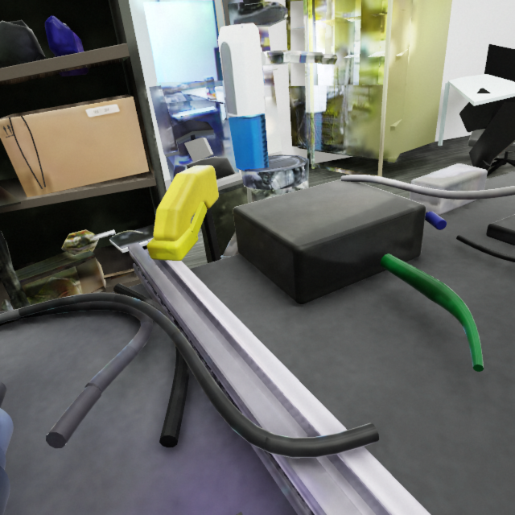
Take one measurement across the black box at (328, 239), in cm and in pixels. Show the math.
True size ≈ 13.3 cm
Edge pixels: (247, 261), (425, 214)
Size in pixels = √((425 - 247)² + (261 - 214)²) = 184 px
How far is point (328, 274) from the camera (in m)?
0.249
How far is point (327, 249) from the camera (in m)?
0.241
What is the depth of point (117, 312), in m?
0.265
